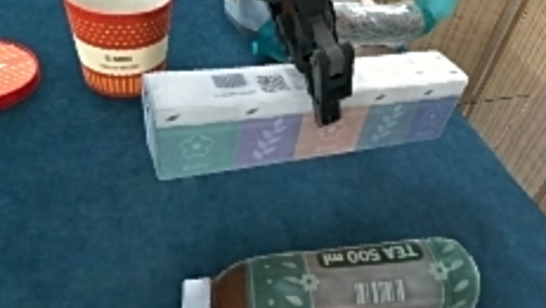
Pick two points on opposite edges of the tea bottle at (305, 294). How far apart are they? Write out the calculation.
Physical size ≈ 20.2 cm
Endpoints: (210, 304), (479, 277)
Apparent size = sqrt((479 - 210)^2 + (304 - 277)^2) = 270 px
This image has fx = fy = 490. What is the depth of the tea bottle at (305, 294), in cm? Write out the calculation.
Distance = focal length * physical size / apparent size = 490 * 20.2 / 270 = 36.7 cm
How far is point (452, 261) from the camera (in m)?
0.381
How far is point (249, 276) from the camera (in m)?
0.351
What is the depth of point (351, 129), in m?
0.421
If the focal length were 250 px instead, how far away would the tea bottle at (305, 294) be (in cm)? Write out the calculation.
Distance = focal length * physical size / apparent size = 250 * 20.2 / 270 = 18.7 cm
